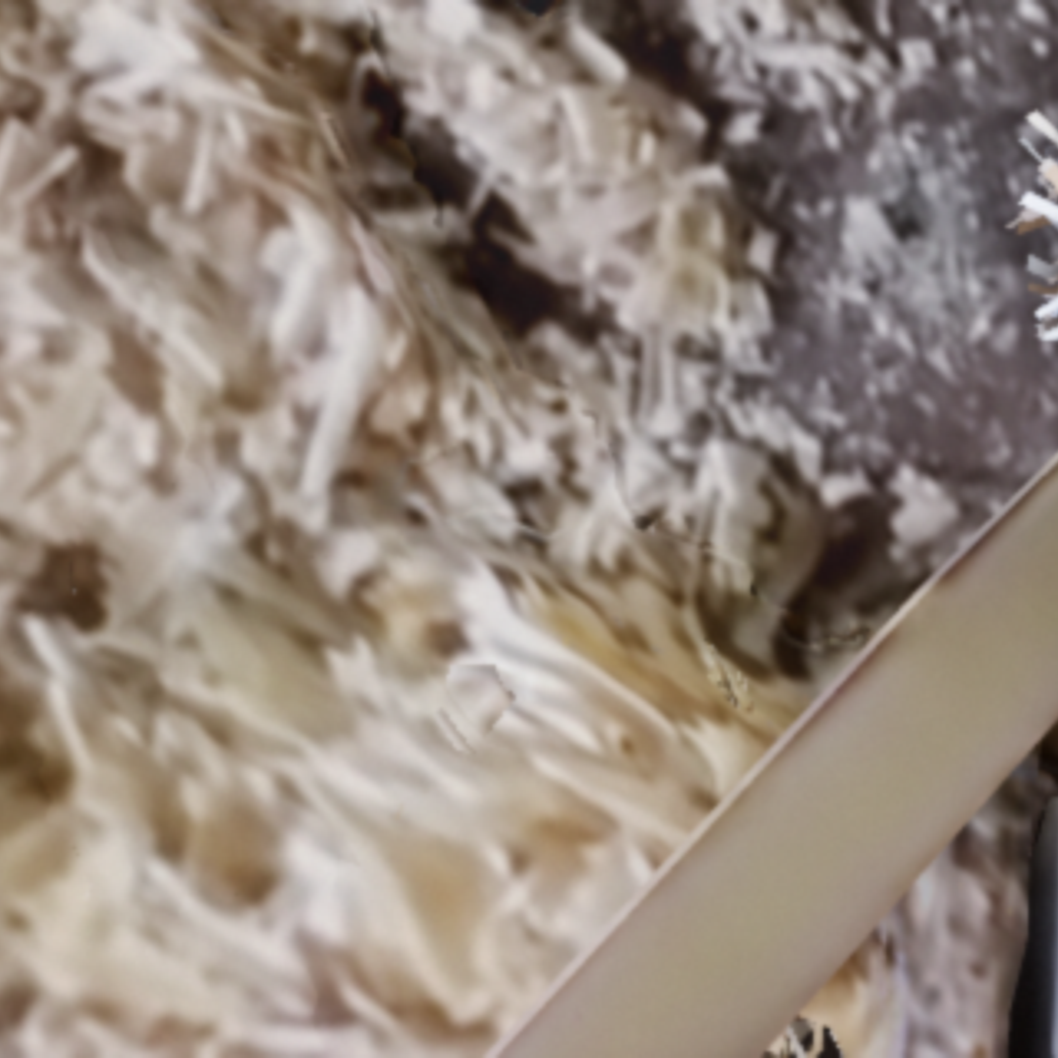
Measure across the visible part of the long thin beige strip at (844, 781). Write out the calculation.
Physical span ≈ 1.6 cm
Edges: (787, 728), (931, 862)
Span in pixels = sqrt((931 - 787)^2 + (862 - 728)^2) = 197 px
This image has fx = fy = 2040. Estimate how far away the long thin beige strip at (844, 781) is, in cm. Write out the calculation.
Depth = focal length * physical span / span in pixels = 2040 * 1.6 / 197 = 16.6 cm
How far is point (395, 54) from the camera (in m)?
0.343
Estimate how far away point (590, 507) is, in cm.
32.8
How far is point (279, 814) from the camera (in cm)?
27.9
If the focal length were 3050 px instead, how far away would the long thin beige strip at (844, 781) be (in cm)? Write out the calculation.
Depth = focal length * physical span / span in pixels = 3050 * 1.6 / 197 = 24.8 cm
